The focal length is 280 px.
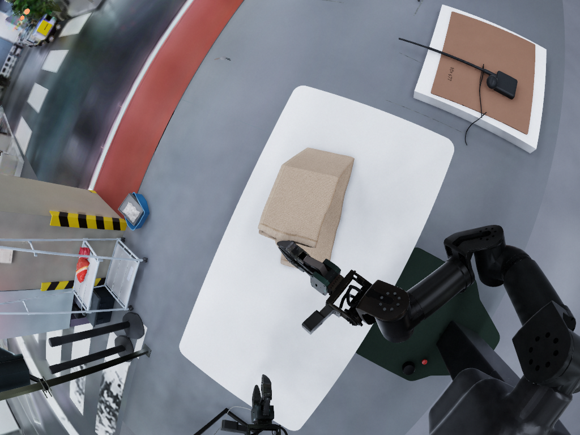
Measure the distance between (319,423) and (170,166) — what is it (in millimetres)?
2296

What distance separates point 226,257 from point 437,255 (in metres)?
1.177

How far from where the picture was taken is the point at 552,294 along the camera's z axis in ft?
0.967

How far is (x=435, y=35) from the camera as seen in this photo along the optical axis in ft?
4.655

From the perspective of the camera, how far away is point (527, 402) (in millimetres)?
217

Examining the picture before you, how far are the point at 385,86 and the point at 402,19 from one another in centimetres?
65.9

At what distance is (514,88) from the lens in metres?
1.179

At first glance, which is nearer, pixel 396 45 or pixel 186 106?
pixel 396 45

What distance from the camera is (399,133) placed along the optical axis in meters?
0.824

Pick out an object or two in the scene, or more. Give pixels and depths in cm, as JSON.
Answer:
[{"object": "black square-ended rod", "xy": [509, 85], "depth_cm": 119.0}, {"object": "white slab", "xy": [506, 131], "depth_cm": 124.8}, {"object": "blue bin", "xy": [142, 221], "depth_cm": 215.9}, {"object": "rack", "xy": [119, 258], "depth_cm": 191.1}, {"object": "long brown towel", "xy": [322, 183], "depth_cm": 70.7}]

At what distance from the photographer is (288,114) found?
3.131 feet

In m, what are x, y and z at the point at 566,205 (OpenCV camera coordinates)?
(1.766, -0.078, 1.140)

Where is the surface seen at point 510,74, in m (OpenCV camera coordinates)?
(1.428, -0.926, 1.224)

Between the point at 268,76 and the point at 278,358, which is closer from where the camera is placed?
the point at 278,358

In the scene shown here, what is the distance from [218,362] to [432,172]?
1.035 m

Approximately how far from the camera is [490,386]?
327mm

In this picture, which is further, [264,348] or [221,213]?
[221,213]

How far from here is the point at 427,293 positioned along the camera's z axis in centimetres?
50.3
